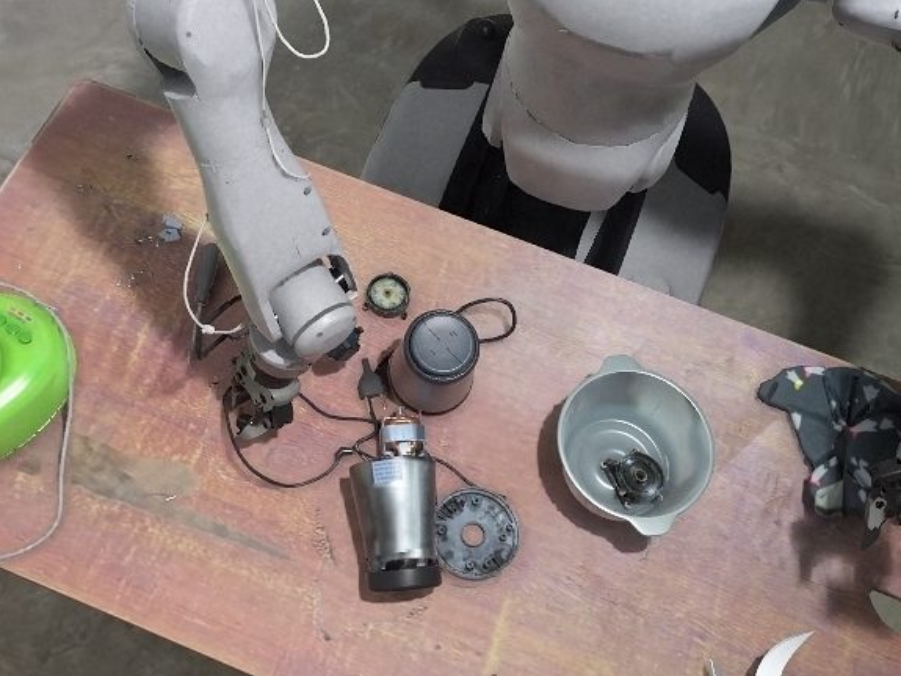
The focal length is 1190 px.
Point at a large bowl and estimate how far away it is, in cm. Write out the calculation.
Location: (673, 432)
Edges: (562, 407), (706, 487)
Apparent size = √((706 − 562)² + (487 − 407)²) = 165 px
Real size ≈ 17.9 cm
Depth = focal length × real size ÷ apparent size = 1190 × 17.9 ÷ 165 = 129.1 cm
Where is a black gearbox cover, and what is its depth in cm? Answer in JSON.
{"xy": [654, 488], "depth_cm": 138.4}
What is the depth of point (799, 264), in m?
2.367
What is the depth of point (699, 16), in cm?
103.3
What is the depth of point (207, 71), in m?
1.000
